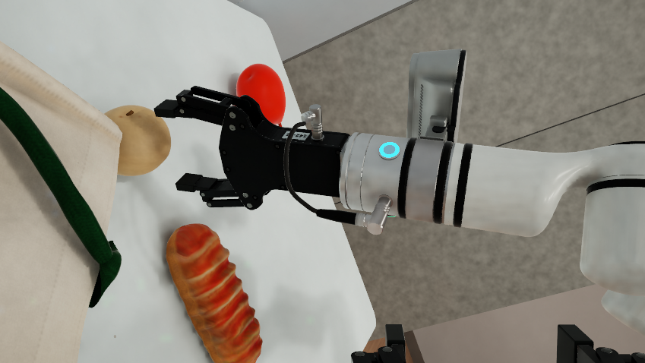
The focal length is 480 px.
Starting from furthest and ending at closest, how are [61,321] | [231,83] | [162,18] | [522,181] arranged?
[231,83] → [162,18] → [522,181] → [61,321]

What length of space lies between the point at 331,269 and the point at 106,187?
0.499m

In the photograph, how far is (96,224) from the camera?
27.5cm

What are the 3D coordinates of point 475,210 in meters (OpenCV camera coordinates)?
(0.098, 0.019, 0.304)

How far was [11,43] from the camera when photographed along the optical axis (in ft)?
1.193

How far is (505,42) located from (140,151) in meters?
0.903

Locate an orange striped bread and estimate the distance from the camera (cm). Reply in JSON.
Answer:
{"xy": [203, 283], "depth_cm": 42.4}

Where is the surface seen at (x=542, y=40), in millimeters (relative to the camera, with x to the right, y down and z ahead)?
(475, -305, 1037)

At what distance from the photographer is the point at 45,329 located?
0.251 meters

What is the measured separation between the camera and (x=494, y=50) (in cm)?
106.1

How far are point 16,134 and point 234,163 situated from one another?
149mm

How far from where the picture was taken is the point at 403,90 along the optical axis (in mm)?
1134

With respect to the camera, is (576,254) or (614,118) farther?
(576,254)

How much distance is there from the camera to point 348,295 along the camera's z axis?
2.638ft

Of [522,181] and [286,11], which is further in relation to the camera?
[286,11]

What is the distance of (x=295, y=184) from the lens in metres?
0.365

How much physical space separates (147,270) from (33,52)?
19.1 centimetres

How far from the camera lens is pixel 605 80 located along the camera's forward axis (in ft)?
3.472
